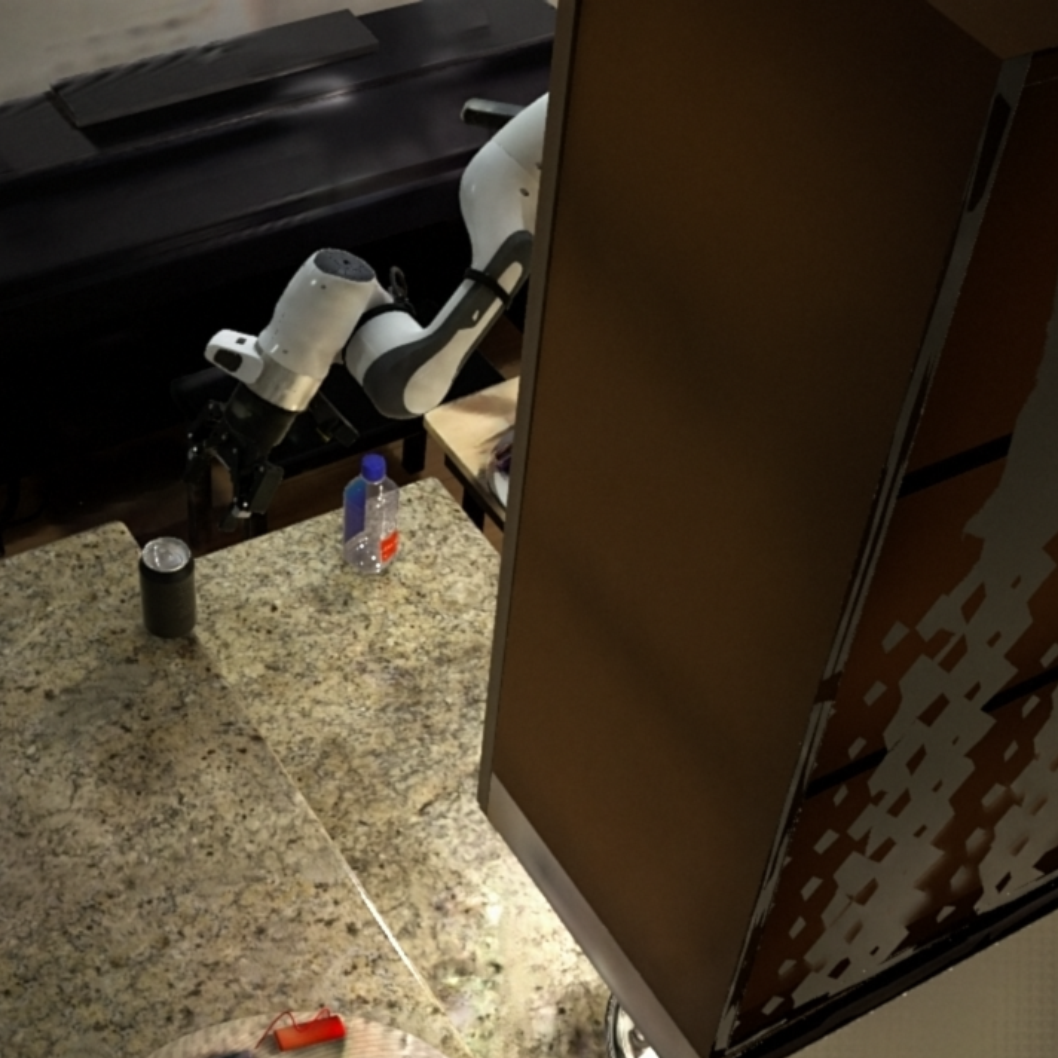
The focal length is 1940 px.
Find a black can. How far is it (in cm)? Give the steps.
Position in the image: (173, 586)
Edge pixels: (165, 538), (170, 638)
Span in the image = sqrt((170 - 165)^2 + (638 - 538)^2) = 100 px
True span ≈ 12.6 cm
Depth = focal length * true span / span in the image = 1940 * 12.6 / 100 = 244.4 cm
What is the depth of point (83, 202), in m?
3.33
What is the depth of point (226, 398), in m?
3.46
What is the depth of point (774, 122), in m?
0.98
